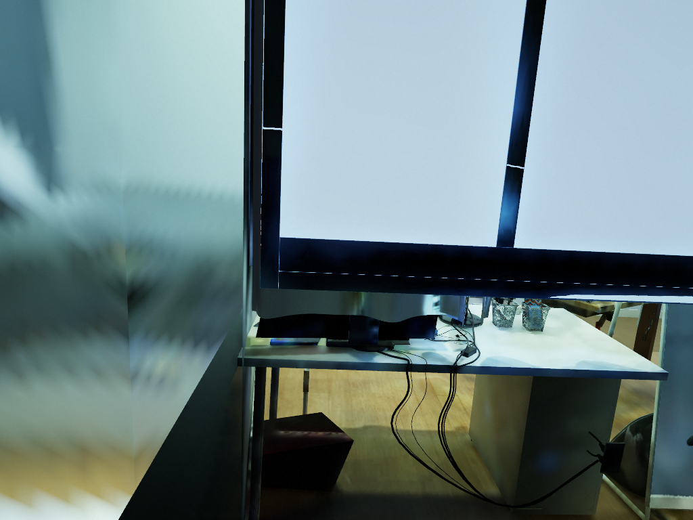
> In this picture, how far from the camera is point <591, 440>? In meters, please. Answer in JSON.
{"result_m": 1.87}
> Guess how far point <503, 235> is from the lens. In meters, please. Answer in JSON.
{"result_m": 1.50}
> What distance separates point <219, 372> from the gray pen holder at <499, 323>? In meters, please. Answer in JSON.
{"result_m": 1.90}
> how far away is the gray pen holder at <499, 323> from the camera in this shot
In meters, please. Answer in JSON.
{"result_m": 2.01}
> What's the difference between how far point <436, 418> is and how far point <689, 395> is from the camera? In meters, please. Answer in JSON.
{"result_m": 0.77}
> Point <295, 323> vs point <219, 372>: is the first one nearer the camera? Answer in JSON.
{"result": true}
